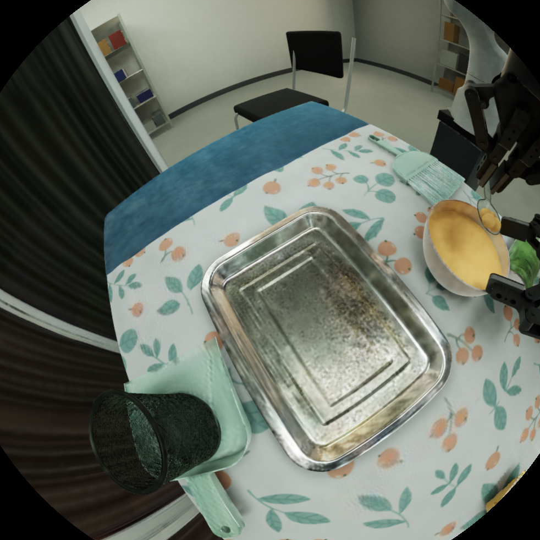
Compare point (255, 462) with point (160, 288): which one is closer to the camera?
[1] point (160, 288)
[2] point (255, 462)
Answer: 2
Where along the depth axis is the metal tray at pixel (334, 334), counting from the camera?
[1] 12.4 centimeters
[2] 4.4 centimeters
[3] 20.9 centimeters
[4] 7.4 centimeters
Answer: 3
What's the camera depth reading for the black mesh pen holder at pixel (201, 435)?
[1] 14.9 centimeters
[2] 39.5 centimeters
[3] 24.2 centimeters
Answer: 1
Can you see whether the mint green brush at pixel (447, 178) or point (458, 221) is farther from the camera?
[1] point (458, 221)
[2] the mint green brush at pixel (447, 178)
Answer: 2
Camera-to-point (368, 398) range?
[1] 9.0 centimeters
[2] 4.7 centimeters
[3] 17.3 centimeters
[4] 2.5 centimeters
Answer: 3
